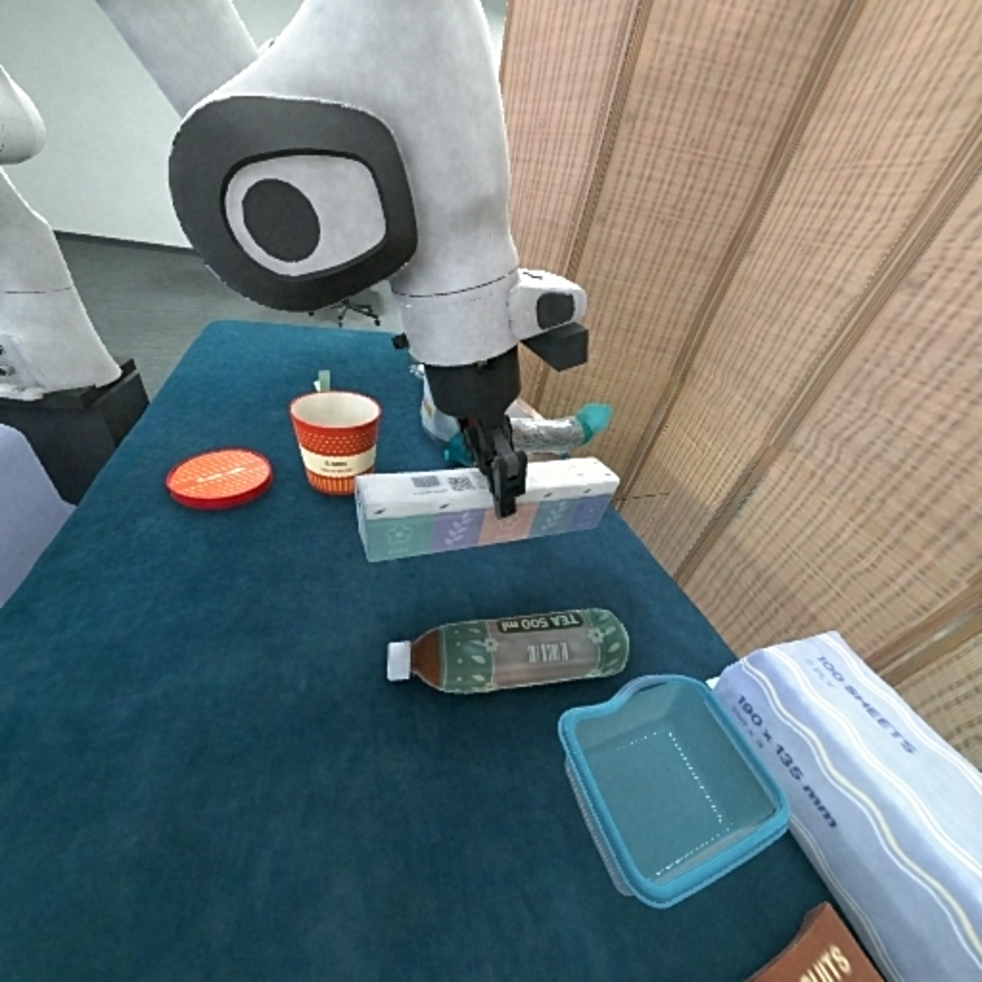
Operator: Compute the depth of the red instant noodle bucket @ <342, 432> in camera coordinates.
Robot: approximately 49.5 centimeters
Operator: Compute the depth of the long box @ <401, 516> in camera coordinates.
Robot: approximately 35.4 centimeters
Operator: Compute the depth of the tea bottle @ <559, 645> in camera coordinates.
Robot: approximately 36.6 centimeters
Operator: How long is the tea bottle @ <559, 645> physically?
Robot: approximately 20.2 centimeters
